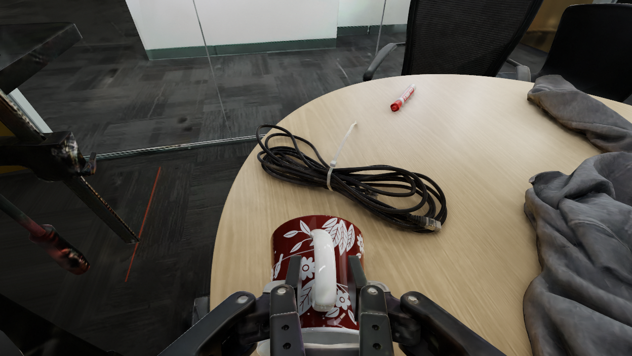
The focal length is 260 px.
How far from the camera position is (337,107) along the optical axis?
554mm

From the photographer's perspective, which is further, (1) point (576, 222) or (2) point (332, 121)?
(2) point (332, 121)

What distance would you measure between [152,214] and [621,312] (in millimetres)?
1501

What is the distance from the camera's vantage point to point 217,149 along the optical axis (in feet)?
5.435

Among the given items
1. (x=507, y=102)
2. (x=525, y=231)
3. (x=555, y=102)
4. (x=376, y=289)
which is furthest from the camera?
(x=507, y=102)

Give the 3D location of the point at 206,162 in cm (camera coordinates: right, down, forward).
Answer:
(-66.7, -9.5, 156.0)

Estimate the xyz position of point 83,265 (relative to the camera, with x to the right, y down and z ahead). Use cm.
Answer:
(-29.8, 11.2, 32.8)

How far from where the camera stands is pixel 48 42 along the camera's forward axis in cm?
26.1

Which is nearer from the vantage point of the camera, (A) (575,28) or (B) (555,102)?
(B) (555,102)

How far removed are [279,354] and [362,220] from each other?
0.256 metres

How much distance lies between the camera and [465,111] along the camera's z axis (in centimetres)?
54.3

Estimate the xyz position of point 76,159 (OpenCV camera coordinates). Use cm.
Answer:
(-21.7, -1.6, 23.2)

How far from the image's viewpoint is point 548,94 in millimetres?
510

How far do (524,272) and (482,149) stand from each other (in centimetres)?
23.3

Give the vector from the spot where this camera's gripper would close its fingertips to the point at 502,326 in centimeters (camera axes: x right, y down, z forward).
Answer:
(17.2, 7.9, 6.7)

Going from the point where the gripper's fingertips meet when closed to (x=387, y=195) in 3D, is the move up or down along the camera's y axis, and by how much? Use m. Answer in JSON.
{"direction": "up", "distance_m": 0.041}

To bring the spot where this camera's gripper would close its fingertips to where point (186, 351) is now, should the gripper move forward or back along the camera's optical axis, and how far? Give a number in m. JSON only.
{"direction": "back", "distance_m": 0.083}

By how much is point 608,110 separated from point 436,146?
12.01 inches

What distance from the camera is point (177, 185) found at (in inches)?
55.71

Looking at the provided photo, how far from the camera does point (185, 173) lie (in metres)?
1.488

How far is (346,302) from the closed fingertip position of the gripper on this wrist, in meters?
0.029

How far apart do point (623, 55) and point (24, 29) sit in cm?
187.7

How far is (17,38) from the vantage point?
0.265m

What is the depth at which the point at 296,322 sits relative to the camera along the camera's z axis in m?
0.103

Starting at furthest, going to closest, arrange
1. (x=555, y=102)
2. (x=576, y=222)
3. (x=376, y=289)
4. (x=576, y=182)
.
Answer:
(x=555, y=102), (x=576, y=182), (x=576, y=222), (x=376, y=289)

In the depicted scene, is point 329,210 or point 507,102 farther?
point 507,102

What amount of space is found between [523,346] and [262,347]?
0.233 meters
